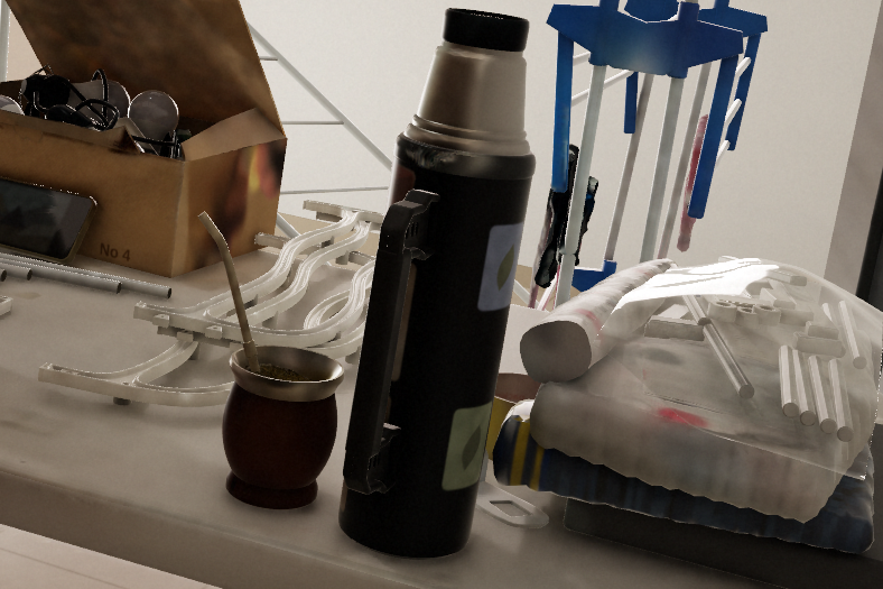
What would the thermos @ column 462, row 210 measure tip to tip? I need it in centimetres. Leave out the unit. 32.9
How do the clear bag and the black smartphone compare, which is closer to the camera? clear bag
